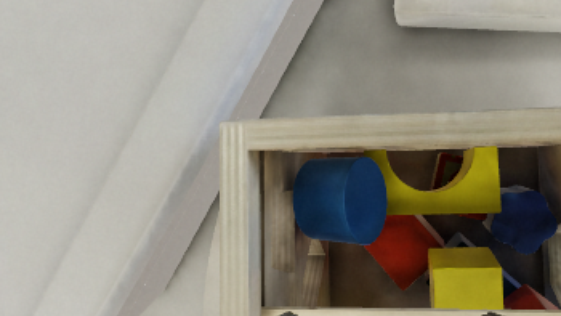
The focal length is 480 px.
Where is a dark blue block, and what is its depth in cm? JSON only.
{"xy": [518, 220], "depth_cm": 23.3}
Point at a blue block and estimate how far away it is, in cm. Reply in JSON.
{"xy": [350, 185], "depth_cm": 19.1}
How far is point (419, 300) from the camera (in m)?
0.274
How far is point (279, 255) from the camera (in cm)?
20.8
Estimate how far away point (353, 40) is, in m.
0.296
